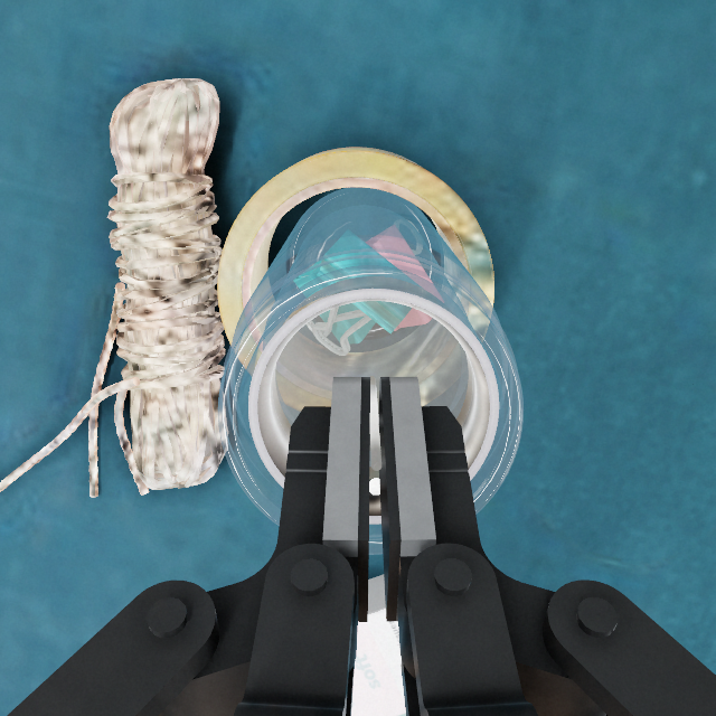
<question>Could you estimate how far the yellow tape roll at (262,219) is from the camera?</question>
<answer>About 26.9 cm</answer>
<question>Depth to pixel (190,107), please.</question>
<answer>About 28.3 cm</answer>
<question>I want to know how far pixel (255,105) is from the camera.</question>
<answer>About 31.1 cm</answer>
<question>I'd like the distance from the camera to pixel (180,658).</question>
<answer>About 9.4 cm</answer>
<question>How far does pixel (653,448) lie from the point of view of this shot?</question>
<answer>About 35.5 cm</answer>
<question>Farther one, pixel (570,201) or pixel (298,704)?</question>
<answer>Pixel (570,201)</answer>
<question>Compute the depth of pixel (327,480) in camera coordinates.</question>
<answer>About 11.7 cm</answer>
<question>What is the true 3D distance from pixel (180,658) to pixel (255,105)?</question>
<answer>About 25.9 cm</answer>
